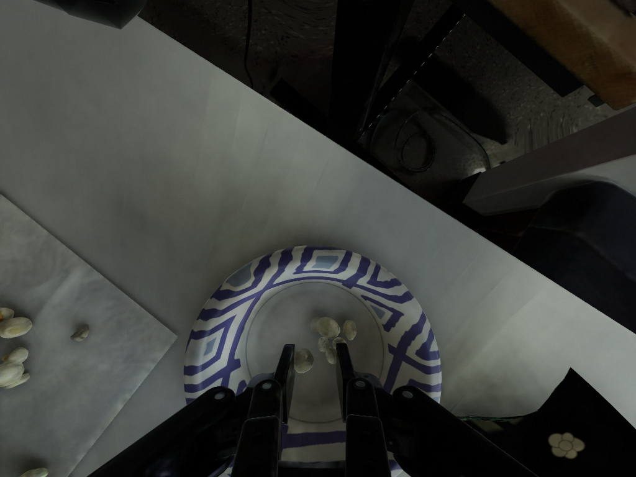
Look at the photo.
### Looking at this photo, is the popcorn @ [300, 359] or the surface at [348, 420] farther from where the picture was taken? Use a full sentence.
For the popcorn @ [300, 359] versus the surface at [348, 420], the deeper object is the popcorn @ [300, 359].

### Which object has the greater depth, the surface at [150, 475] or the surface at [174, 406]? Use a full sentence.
Seen from the camera, of the surface at [150, 475] and the surface at [174, 406] the further one is the surface at [174, 406].

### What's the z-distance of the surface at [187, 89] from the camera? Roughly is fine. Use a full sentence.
From the viewpoint of this photo, the surface at [187, 89] is 0.16 metres away.

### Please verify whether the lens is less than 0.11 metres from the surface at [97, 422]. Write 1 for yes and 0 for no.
0

